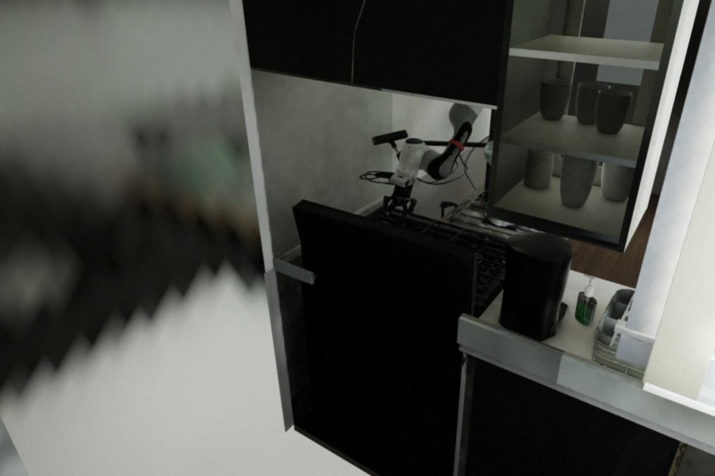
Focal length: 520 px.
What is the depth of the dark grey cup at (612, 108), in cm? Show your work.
Physical size ~ 12.6 cm
Opposite edges: (607, 134), (616, 89)
Size in pixels = sqrt((616 - 607)**2 + (134 - 89)**2) = 46 px
Depth = focal length * physical size / size in pixels = 520 * 12.6 / 46 = 142.4 cm
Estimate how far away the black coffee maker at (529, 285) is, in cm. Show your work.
Physical size ~ 19.4 cm
Opposite edges: (504, 283), (565, 289)
Size in pixels = sqrt((565 - 504)**2 + (289 - 283)**2) = 61 px
Depth = focal length * physical size / size in pixels = 520 * 19.4 / 61 = 165.4 cm
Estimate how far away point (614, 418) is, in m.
1.518
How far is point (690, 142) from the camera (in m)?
1.108
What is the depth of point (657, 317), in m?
1.295
